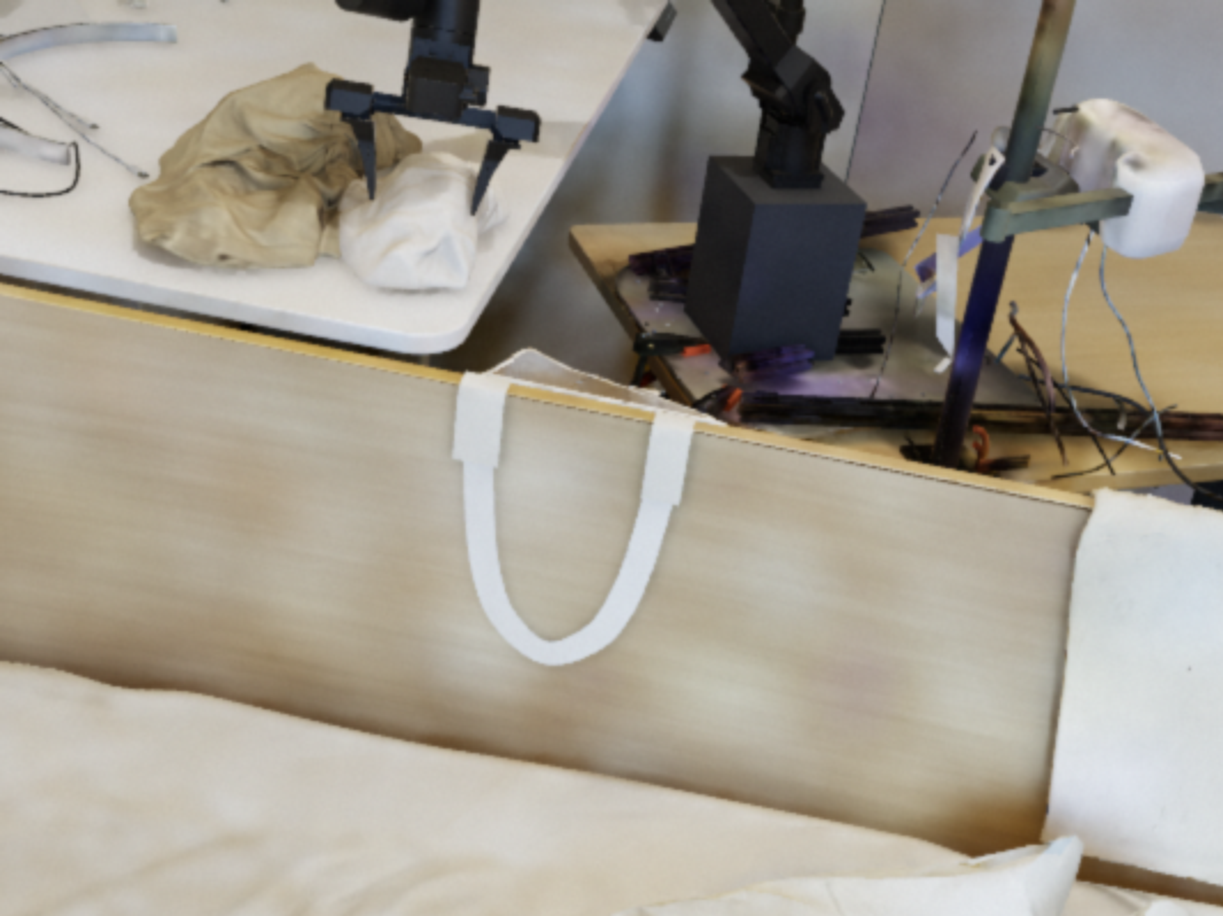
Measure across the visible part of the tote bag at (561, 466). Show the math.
Real size ~ 23.8 cm
Edges: (488, 619), (604, 378)
Apparent size = sqrt((604 - 488)**2 + (619 - 378)**2) = 267 px
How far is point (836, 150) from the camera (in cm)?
284.0
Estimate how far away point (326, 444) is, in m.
1.321
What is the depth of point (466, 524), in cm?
134.2
